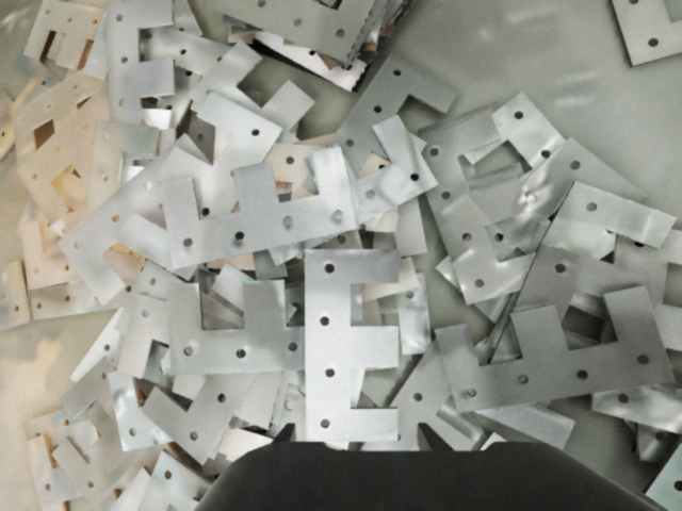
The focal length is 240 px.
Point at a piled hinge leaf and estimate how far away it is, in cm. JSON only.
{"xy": [144, 336], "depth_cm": 14.7}
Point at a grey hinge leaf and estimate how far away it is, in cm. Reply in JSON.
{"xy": [376, 346], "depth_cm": 12.8}
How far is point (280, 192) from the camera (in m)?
0.151
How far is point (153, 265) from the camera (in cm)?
15.1
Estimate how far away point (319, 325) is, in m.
0.127
